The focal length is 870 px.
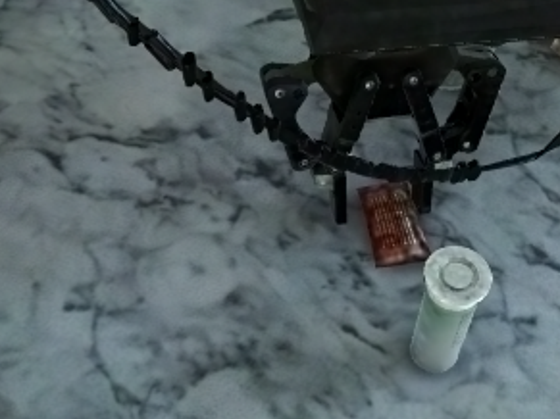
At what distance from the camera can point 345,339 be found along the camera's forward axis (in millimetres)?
509

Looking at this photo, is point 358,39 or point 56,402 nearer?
point 358,39

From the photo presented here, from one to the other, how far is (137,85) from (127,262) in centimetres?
14.6

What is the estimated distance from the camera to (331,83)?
1.585 ft

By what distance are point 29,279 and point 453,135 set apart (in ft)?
0.87

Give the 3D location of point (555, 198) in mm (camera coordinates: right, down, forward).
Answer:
(184, -7, 568)

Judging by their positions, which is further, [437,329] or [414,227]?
[414,227]

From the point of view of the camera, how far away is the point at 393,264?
535 mm

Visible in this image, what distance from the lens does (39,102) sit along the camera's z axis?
617 mm

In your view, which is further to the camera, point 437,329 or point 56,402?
point 56,402

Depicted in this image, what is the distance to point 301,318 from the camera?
20.36 inches

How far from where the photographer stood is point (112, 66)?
0.64 metres

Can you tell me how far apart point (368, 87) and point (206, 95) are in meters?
0.16

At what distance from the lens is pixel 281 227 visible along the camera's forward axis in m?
0.56

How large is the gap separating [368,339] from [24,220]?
225 mm

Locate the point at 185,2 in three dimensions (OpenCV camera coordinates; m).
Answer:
(-0.069, -0.155, 0.676)

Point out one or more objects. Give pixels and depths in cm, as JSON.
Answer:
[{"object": "small red packet", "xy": [387, 204], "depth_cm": 55.4}]

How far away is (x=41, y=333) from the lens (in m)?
0.51
